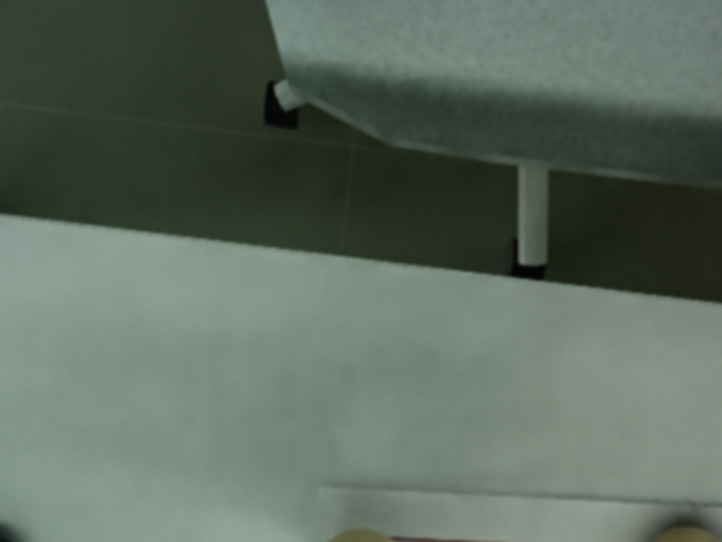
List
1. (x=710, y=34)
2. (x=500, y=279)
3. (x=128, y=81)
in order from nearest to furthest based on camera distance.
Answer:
(x=500, y=279) → (x=710, y=34) → (x=128, y=81)

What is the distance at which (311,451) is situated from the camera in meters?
0.214

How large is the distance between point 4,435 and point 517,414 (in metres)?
0.149

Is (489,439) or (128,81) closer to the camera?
(489,439)

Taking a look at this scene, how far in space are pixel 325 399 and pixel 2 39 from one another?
3.011ft

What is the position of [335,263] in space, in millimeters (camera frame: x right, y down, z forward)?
(-7, -2, 213)

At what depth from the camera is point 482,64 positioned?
0.475m

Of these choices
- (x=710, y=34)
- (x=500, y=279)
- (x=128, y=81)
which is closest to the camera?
(x=500, y=279)

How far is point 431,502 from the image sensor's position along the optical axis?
8.35 inches

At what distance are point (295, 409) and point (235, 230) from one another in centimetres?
75.7

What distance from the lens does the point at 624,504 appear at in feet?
0.695

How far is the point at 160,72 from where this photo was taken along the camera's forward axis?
3.111 ft

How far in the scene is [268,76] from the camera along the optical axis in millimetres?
948

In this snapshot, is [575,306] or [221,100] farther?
[221,100]

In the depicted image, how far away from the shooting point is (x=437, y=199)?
951 mm

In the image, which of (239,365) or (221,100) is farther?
(221,100)

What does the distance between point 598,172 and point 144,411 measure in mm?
390

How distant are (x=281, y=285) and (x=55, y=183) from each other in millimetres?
833

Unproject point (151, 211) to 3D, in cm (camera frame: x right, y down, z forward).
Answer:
(-26.7, -7.6, 95.2)

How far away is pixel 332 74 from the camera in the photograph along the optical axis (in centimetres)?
48.4

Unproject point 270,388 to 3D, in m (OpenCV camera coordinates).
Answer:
(-0.026, 0.034, 0.214)

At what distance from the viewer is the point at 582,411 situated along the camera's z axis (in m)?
0.214

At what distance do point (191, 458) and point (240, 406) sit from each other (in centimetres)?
2.1
